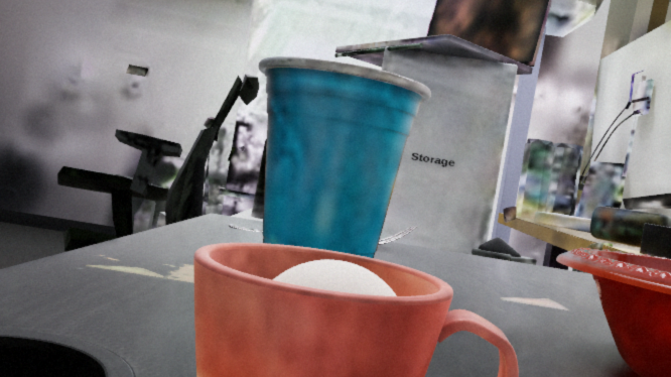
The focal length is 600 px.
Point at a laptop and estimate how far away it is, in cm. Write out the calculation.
Location: (472, 26)
Edge pixels: (340, 57), (549, 12)
Apparent size = √((549 - 340)² + (57 - 12)²) = 214 px
Real size ≈ 45.4 cm
Distance from the camera = focal length · real size / apparent size = 600 · 45.4 / 214 = 127.3 cm
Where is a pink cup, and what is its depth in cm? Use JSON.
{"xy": [365, 352], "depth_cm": 11.5}
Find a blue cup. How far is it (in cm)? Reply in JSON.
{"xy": [330, 143], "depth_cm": 30.4}
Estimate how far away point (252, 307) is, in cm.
11.3
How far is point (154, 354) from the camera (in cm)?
20.3
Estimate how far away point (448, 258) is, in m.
0.621
